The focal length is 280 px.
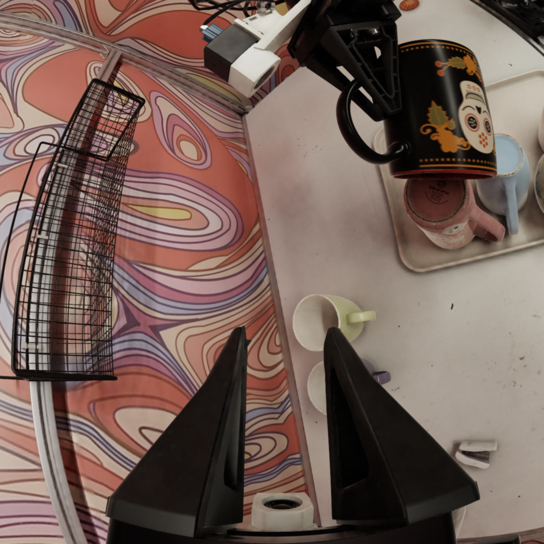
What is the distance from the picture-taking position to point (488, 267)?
307mm

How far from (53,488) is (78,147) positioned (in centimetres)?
50.4

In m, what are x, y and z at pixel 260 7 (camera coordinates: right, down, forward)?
(-0.009, -0.194, 0.140)

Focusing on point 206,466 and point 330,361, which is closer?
point 206,466

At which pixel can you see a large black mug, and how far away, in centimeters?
[451, 81], 14.3 centimeters

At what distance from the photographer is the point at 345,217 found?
489mm

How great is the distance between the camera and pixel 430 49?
140mm

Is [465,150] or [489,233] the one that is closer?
[465,150]

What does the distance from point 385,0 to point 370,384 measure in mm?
231

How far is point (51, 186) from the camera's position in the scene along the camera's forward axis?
308 mm

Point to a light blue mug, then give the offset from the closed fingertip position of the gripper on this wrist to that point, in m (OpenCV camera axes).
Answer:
(502, 199), offset (0.275, -0.115, 0.141)

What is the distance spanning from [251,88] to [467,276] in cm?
36.1

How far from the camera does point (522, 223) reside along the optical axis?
270 millimetres

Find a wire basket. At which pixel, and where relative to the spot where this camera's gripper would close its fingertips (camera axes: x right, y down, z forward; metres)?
(43, 377), offset (-0.171, 0.049, 0.034)

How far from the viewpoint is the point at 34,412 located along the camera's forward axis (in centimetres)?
21.2

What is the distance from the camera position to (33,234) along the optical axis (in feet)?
0.885

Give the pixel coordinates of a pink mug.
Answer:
(434,201)

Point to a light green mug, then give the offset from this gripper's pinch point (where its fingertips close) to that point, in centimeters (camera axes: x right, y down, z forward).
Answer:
(341,316), offset (8.7, 3.2, 25.3)

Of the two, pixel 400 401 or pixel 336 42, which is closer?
pixel 336 42

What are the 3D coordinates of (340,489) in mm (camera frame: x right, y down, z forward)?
(24, 77, 76)

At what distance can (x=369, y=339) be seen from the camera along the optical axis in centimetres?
42.8

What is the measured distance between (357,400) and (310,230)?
0.491 metres
